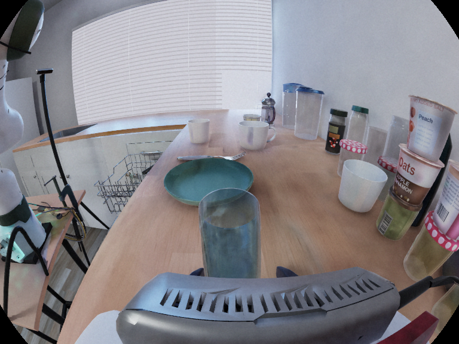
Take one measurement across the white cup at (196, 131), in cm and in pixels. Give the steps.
Actual size ≈ 7.4 cm
Opposite edges: (188, 131), (209, 131)
Size in the image = 209 − 188 = 21 px
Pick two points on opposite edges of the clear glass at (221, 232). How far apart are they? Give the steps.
Actual size ≈ 7.0 cm
Opposite edges: (199, 232), (260, 232)
Size in the image = 260 − 199 = 61 px
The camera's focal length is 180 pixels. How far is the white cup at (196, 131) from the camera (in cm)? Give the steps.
Distance = focal length × actual size ÷ size in the image = 180 × 7.4 ÷ 21 = 63.4 cm
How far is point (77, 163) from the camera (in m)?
1.05
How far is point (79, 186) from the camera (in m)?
1.13
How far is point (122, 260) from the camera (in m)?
0.21
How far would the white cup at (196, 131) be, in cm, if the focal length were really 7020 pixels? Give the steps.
Distance = focal length × actual size ÷ size in the image = 7020 × 7.4 ÷ 21 = 2473.7 cm
